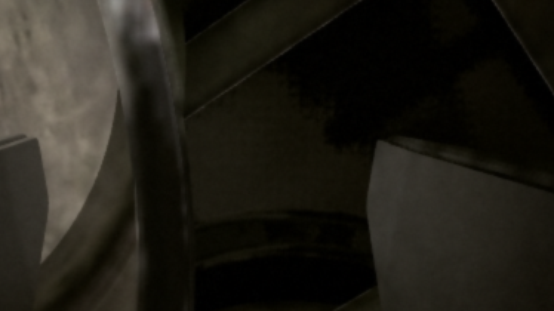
Distance from pixel column 51, row 310 to pixel column 310, row 136, in cm? Just the number. 8
From the camera's viewpoint, is pixel column 448, row 104 closer in than pixel column 51, row 310? No
I'm trying to figure out if pixel column 190, row 255 or pixel column 310, row 136 is closer to the camera. Which? pixel column 190, row 255
Seen from the camera, which is farther off, pixel column 270, row 246 or pixel column 548, row 212? pixel column 270, row 246
i need the depth for pixel column 348, row 99
(Unit: cm) Just the number. 22
How far apart, point to point, are pixel column 448, row 104 and pixel column 348, row 99, in cm? Just the number. 2
Estimate the real-world distance between pixel column 270, row 246 and pixel column 190, row 255. (Unit: cm) Just the number. 15
